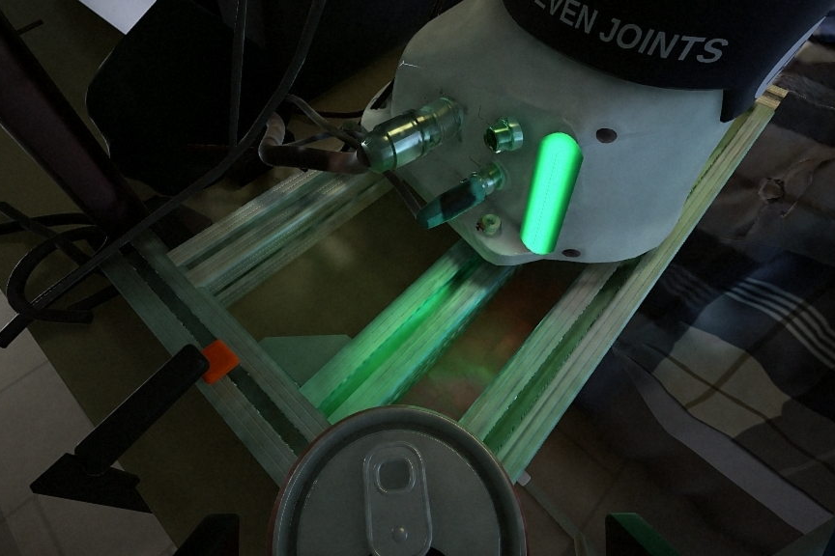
**Question:** Point 528,307, left of the hand or right of it?
**Answer:** Right

**Question:** In this wrist-cam shot, is point 40,105 on the left or the right side of the fingers?
**Answer:** Left

**Question:** Tell me whether point 685,166 is left or right of the end effector.
**Answer:** Right

**Question:** Measure how far point 528,307 sits above or below the gripper's centerline in the wrist view.
**Answer:** Up: 4.9 cm

**Question:** Tell me whether point 40,105 is above or below the gripper axis in the wrist view, and how far.
**Answer:** Up: 14.7 cm

**Question:** what's the forward distance to point 685,166 from the fingertips along the tool axis
**Answer:** 9.5 cm

**Question:** How far forward along the gripper's axis does point 40,105 sit relative to the gripper's fingertips?
**Answer:** 8.4 cm

**Question:** How far does the arm still need to advance before the fingertips are even with point 528,307?
**Answer:** 18.6 cm

